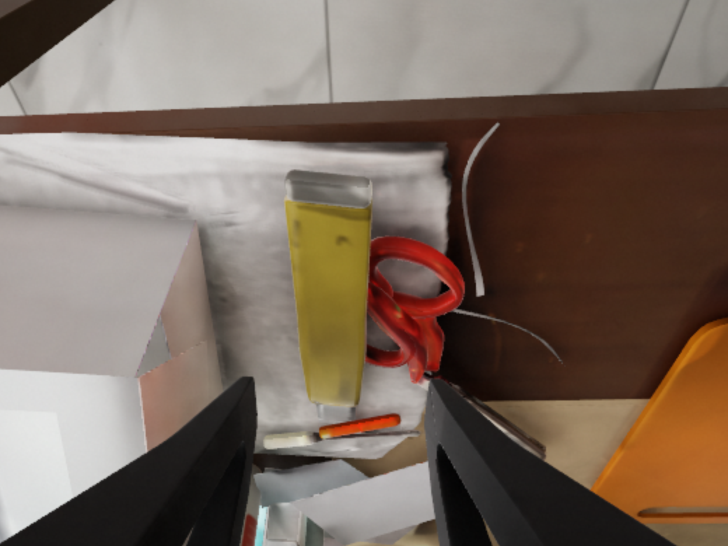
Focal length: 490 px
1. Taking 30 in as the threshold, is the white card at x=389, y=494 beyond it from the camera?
no
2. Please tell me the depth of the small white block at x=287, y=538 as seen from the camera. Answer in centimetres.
31.2 cm
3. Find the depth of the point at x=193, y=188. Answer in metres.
0.174 m
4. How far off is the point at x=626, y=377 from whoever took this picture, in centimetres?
26.2 cm
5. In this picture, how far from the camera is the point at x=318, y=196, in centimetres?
14.8 cm
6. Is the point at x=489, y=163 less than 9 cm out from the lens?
no
